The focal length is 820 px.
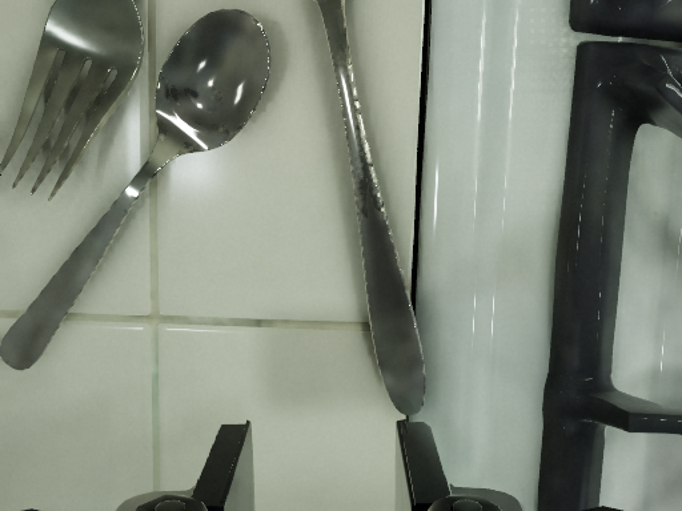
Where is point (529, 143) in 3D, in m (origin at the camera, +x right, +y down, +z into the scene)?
(0.059, -0.035, 0.256)

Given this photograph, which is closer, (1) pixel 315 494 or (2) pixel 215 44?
(2) pixel 215 44

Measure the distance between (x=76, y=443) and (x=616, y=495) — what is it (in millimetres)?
181

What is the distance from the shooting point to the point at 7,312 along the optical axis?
0.26m

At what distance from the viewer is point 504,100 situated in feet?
0.83

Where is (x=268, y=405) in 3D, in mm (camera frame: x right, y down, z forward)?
(-23, 48, 261)

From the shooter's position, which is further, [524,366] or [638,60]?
[524,366]

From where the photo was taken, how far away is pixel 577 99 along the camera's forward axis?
25.0 cm

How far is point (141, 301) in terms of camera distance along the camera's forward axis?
0.840 ft

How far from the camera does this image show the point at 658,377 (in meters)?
0.29

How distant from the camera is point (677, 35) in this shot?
0.24 metres

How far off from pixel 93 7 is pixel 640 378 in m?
0.21

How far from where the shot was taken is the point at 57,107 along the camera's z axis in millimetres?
237

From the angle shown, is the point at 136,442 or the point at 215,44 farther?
the point at 136,442

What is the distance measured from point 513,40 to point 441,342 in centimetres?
9.6

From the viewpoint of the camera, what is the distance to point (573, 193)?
0.825 feet

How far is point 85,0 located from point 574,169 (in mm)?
153
